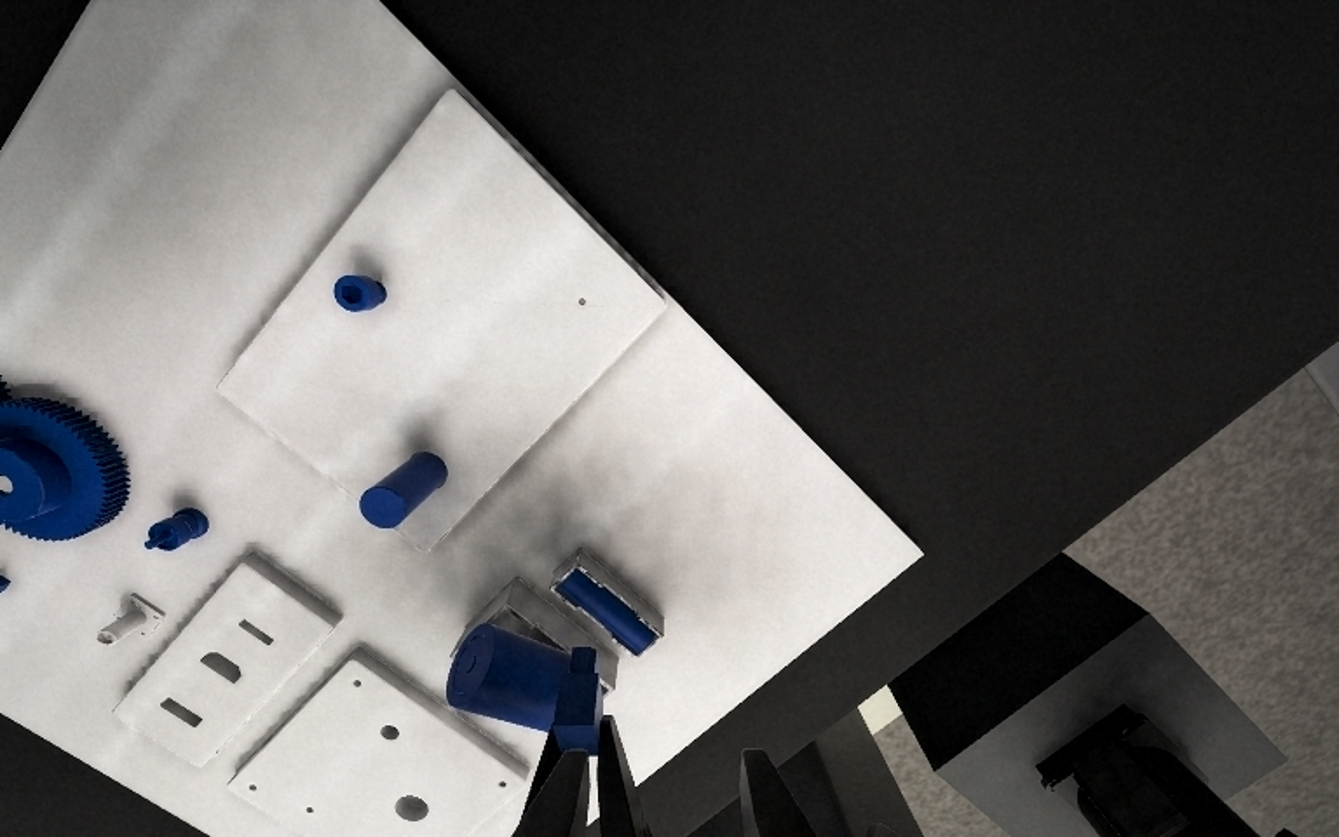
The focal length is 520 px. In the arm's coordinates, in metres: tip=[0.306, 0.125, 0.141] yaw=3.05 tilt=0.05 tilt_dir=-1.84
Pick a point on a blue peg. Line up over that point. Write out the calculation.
Blue peg: at (396, 494)
Going straight down, the gripper lands at: (664, 479)
Gap right in the image ≈ -0.094 m
Gap up in the image ≈ 0.014 m, after correcting for the viewing angle (in raw pixels, the point is below the landing spot)
Image right, in the arm's axes = (cos(yaw), sin(yaw)) = (cos(3.05), sin(3.05)) = (-0.996, 0.091)
Image up, in the arm's axes = (-sin(yaw), cos(yaw)) = (-0.091, -0.996)
Move = gap right × image right + gap up × image up = -0.094 × (-0.996, 0.091) + 0.014 × (-0.091, -0.996) = (0.092, -0.022) m
Target = tip + move = (0.306, 0.125) + (0.092, -0.022) = (0.398, 0.103) m
Length of the move = √(0.092² + (-0.022)²) = 0.095 m
Already lined up (within 0.02 m)? 0.095 ≥ 0.02, so no
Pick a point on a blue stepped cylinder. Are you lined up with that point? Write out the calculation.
Blue stepped cylinder: at (164, 534)
Going straight down, the gripper lands at: (664, 479)
Gap right in the image ≈ -0.213 m
Gap up in the image ≈ -0.019 m
Image right, in the arm's axes = (cos(yaw), sin(yaw)) = (cos(3.05), sin(3.05)) = (-0.996, 0.091)
Image up, in the arm's axes = (-sin(yaw), cos(yaw)) = (-0.091, -0.996)
Move = gap right × image right + gap up × image up = -0.213 × (-0.996, 0.091) + (-0.019) × (-0.091, -0.996) = (0.214, 0.000) m
Target = tip + move = (0.306, 0.125) + (0.214, 0.000) = (0.520, 0.125) m
Length of the move = √(0.214² + 0.000²) = 0.214 m
Lined up (within 0.02 m)? 0.214 ≥ 0.02, so no
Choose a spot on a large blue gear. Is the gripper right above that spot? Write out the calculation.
Large blue gear: at (79, 461)
Going straight down, the gripper lands at: (664, 479)
Gap right in the image ≈ -0.244 m
Gap up in the image ≈ 0.013 m
Image right, in the arm's axes = (cos(yaw), sin(yaw)) = (cos(3.05), sin(3.05)) = (-0.996, 0.091)
Image up, in the arm's axes = (-sin(yaw), cos(yaw)) = (-0.091, -0.996)
Move = gap right × image right + gap up × image up = -0.244 × (-0.996, 0.091) + 0.013 × (-0.091, -0.996) = (0.242, -0.035) m
Target = tip + move = (0.306, 0.125) + (0.242, -0.035) = (0.548, 0.090) m
Length of the move = √(0.242² + (-0.035)²) = 0.245 m
Lined up (within 0.02 m)? 0.245 ≥ 0.02, so no
